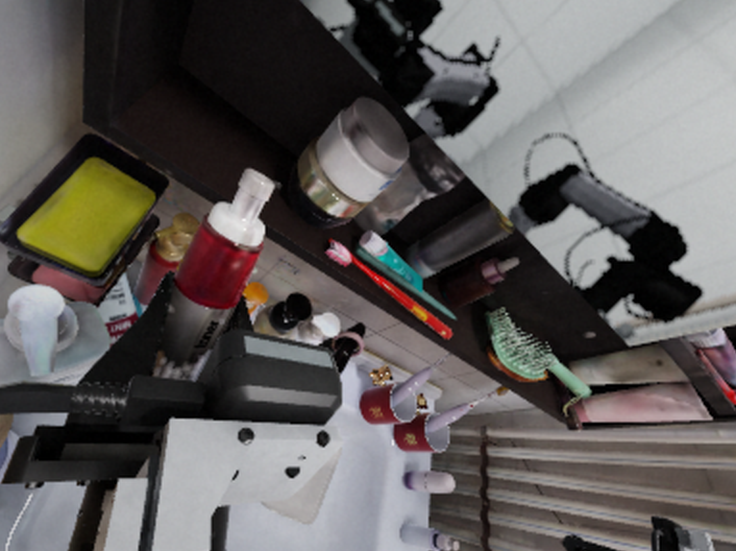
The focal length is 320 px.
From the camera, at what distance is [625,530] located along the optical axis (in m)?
0.592

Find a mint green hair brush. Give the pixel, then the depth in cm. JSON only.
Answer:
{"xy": [525, 365], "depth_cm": 45.1}

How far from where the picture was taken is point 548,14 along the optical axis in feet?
0.519

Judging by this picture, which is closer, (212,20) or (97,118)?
(97,118)

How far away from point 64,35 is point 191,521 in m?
0.339

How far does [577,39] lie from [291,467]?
0.214 metres

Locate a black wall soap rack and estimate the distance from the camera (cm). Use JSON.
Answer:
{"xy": [89, 144], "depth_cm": 31.5}

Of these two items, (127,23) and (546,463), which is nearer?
(127,23)

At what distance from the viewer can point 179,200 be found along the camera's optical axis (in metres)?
0.439

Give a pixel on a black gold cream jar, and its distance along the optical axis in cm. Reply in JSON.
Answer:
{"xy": [316, 215], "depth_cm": 29.1}

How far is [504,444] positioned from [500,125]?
0.887m

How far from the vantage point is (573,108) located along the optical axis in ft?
0.606

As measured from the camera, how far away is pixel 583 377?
534 mm

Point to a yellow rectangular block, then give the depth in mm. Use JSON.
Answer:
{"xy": [106, 202], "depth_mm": 295}

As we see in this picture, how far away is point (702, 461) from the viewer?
545mm

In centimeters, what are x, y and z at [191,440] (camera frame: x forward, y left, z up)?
(6.7, 4.2, -3.9)

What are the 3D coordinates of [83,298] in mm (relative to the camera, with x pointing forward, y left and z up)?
(314, 305, -28)

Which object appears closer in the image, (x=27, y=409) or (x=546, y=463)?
(x=27, y=409)

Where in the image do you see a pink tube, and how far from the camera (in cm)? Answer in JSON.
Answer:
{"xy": [600, 407], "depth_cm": 50.6}

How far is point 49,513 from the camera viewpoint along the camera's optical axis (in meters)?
0.343

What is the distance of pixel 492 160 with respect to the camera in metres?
0.210

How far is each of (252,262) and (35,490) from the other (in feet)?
1.503
